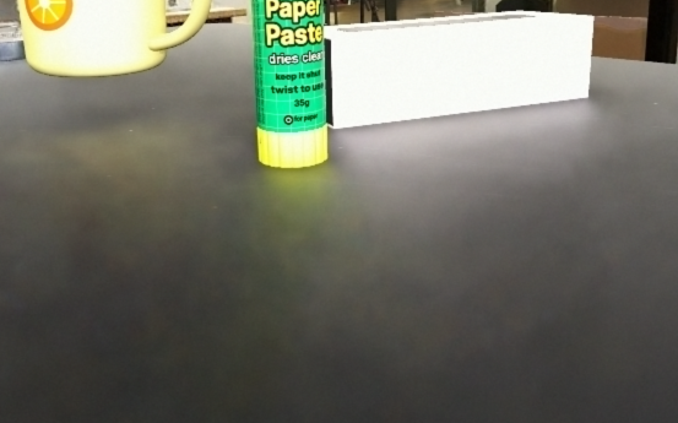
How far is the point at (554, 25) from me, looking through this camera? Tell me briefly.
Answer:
The z-distance from the camera to the point at (554, 25) is 14.6 inches.
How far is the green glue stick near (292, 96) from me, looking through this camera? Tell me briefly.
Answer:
The camera sees the green glue stick near (292, 96) at a depth of 10.6 inches.
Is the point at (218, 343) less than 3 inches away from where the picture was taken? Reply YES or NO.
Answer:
NO
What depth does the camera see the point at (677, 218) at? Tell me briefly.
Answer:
The point at (677, 218) sits 8.8 inches from the camera.
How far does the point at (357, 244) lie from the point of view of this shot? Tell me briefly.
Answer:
The point at (357, 244) appears at a camera distance of 8.1 inches.
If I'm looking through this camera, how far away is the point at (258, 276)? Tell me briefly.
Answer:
From where the picture was taken, the point at (258, 276) is about 7.3 inches away.
